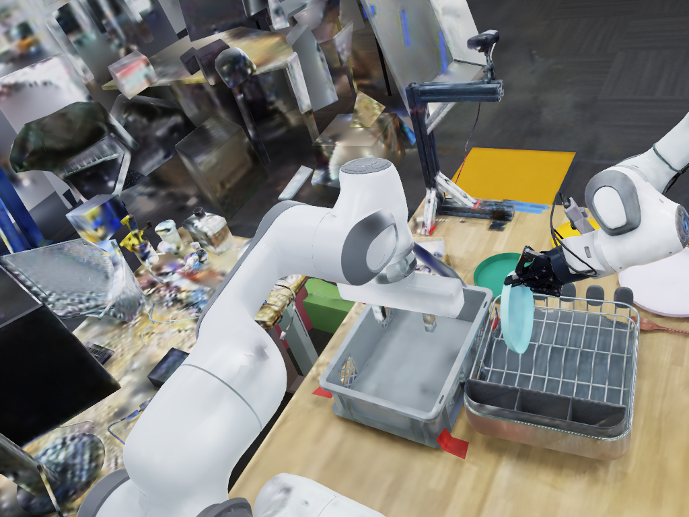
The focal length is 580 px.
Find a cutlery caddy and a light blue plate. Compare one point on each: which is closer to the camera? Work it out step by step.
Cutlery caddy: pixel (550, 406), depth ≈ 115.5 cm
Light blue plate: pixel (523, 316), depth ≈ 132.1 cm
Depths: 115.5 < 132.1
Answer: cutlery caddy
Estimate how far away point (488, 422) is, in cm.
117.4
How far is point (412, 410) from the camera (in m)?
1.22
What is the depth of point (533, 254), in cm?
112.0
